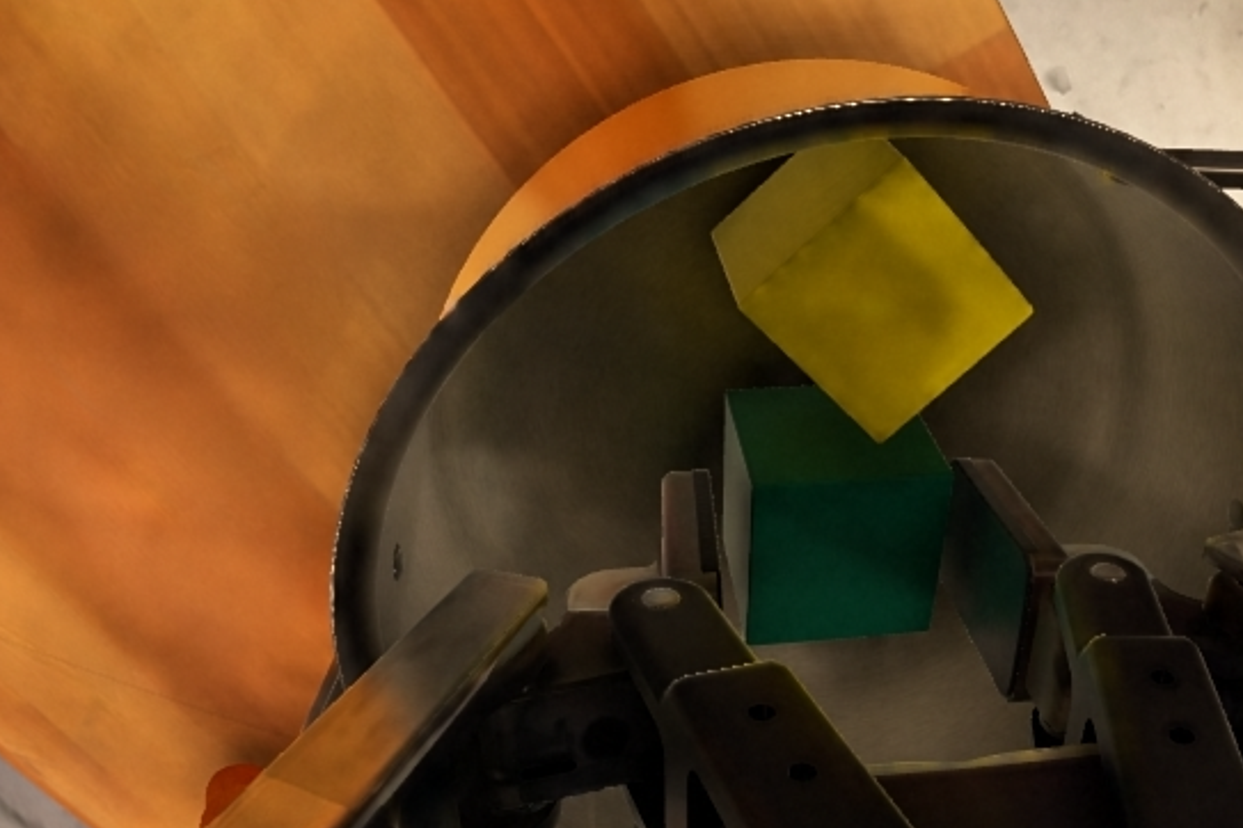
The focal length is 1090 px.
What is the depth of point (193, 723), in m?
0.207
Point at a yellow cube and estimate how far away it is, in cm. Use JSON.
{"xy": [903, 296], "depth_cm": 13.6}
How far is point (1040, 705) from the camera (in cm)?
13.0
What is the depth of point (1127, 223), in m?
0.145
